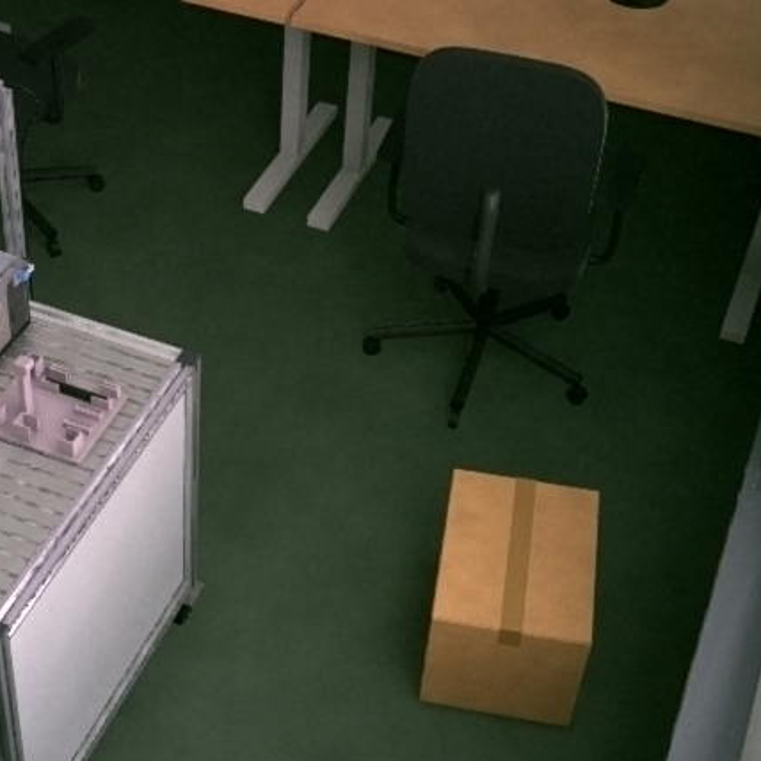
Prompt: Give me the width of the floor carton seen at [514, 610], please. Round it.
Response: 0.3 m

Prompt: I need the length of the floor carton seen at [514, 610]. Round it.
Response: 0.5 m

Prompt: What's the distance from my viewpoint to the parts holder seen at [52, 422]? Round it.
Response: 2.8 m

Prompt: What's the depth of the floor carton seen at [514, 610] in this frame? Round it.
Response: 3.2 m

